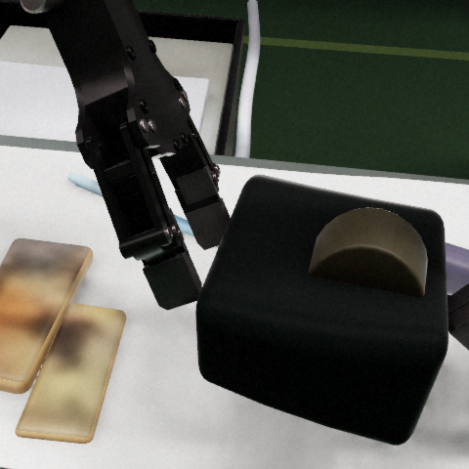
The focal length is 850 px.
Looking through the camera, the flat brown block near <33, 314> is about eighteen inches away.
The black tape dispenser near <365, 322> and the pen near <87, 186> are eleven inches apart.
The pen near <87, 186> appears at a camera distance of twenty-two inches.
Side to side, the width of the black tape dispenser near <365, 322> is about four inches.
